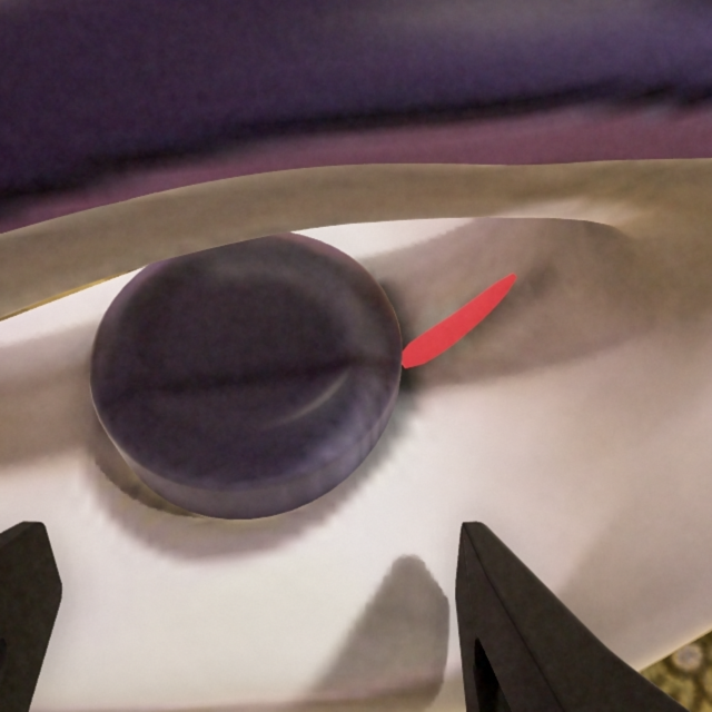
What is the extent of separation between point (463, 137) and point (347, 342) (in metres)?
0.046

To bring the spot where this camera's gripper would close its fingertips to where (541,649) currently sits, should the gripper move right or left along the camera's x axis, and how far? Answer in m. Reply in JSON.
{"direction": "right", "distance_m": 0.030}

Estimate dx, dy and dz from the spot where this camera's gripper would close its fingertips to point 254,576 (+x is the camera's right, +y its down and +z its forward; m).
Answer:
(-0.002, 0.007, 0.010)

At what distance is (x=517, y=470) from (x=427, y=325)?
1.20 inches

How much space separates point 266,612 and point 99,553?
30 mm

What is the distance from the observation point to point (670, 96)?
0.214 ft

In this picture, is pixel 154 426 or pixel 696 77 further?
pixel 154 426

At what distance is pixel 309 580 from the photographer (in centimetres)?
10.4

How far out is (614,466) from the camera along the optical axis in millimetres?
104

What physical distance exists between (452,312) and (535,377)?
21 millimetres

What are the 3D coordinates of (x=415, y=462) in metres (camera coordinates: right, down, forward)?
(0.010, 0.017, 0.109)

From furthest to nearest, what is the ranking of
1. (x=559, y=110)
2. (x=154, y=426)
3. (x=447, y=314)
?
(x=447, y=314) > (x=154, y=426) > (x=559, y=110)

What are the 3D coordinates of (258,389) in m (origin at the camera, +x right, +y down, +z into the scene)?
(-0.015, 0.005, 0.101)

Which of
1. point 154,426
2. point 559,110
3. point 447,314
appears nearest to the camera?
point 559,110

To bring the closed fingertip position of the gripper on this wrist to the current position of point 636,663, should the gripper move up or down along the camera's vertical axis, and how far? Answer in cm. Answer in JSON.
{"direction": "down", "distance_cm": 2.3}

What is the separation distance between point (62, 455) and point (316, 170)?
0.258ft

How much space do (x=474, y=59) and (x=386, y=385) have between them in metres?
0.055

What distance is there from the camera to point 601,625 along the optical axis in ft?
0.341

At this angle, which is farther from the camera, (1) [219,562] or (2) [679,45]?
(1) [219,562]

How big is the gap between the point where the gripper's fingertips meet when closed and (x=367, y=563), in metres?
0.019

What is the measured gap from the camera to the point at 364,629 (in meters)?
0.102

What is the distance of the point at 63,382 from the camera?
0.406 feet

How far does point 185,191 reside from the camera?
0.208 ft

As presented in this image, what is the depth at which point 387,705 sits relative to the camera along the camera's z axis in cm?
10.3

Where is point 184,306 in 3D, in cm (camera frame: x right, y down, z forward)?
(-2.9, -0.8, 11.0)

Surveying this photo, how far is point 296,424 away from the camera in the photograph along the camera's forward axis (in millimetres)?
97
